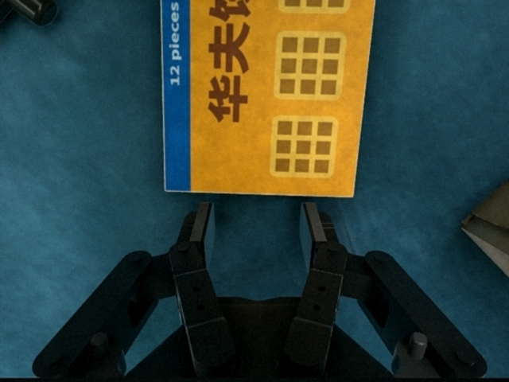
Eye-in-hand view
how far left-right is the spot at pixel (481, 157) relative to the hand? Probably 0.123 m right.
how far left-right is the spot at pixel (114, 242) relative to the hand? Probably 0.082 m left.
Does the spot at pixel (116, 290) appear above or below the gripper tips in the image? The spot at pixel (116, 290) appears below the gripper tips in the image.
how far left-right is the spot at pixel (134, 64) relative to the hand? Probably 0.064 m left.
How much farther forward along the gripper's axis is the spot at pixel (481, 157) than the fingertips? 0.020 m ahead.
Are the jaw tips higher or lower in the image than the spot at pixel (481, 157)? The jaw tips are lower in the image.
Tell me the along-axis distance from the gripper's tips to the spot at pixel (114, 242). 0.006 m or so.
